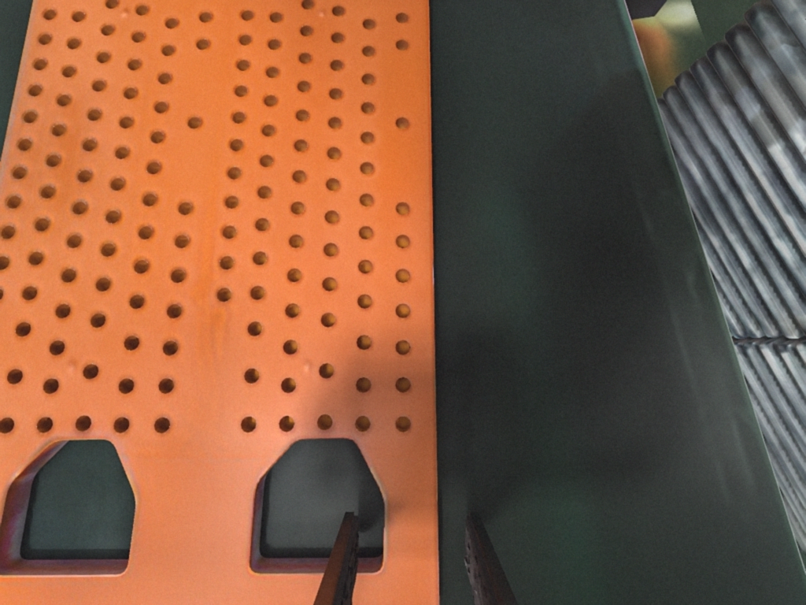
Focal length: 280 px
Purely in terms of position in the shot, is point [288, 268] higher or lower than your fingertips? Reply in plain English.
In the shot, point [288, 268] appears higher than the fingertips.
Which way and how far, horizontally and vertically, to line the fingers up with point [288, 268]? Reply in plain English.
You point straight at point [288, 268] after moving 2.6 in to the left and 5.0 in up.
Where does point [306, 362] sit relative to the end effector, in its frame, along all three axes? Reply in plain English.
To bring the fingertips to point [306, 362], the gripper must move 2.1 in to the left, 3.1 in up and 0.5 in forward.
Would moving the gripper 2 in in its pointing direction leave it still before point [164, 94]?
No
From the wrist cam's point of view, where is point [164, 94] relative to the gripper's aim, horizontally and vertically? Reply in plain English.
The alignment correction needed for point [164, 94] in the gripper's own frame is 5.6 in to the left and 9.0 in up.
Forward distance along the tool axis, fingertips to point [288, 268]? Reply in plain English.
Measured along the approach axis, the fingertips are short of point [288, 268] by 0.8 in.
